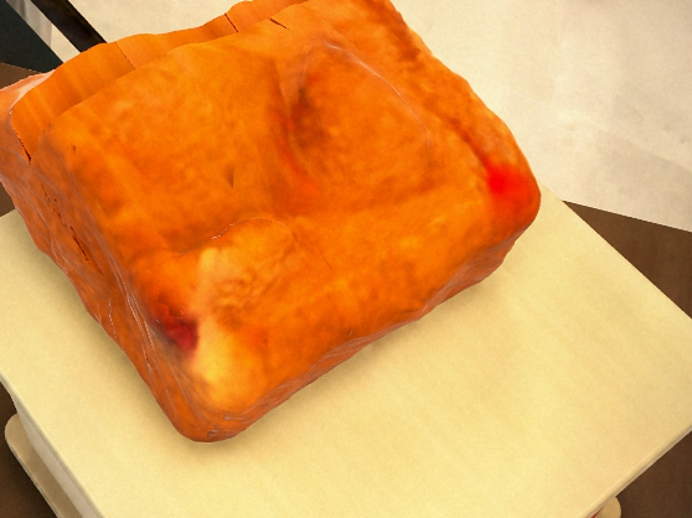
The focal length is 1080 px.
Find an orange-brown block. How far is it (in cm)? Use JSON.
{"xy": [251, 228], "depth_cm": 21.8}
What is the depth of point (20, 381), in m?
0.257
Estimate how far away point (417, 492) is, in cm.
24.8
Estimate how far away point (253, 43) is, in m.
0.245
